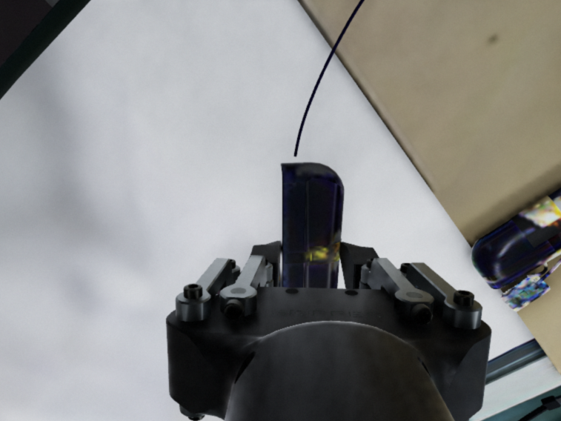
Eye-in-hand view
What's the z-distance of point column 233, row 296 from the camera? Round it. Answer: Roughly 12 cm.
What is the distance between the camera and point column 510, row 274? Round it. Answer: Roughly 29 cm.
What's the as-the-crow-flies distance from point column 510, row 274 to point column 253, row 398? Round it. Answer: Roughly 27 cm.
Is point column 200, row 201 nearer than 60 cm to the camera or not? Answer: Yes.
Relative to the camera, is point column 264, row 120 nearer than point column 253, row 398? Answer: No.
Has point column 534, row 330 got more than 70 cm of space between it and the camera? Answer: No.
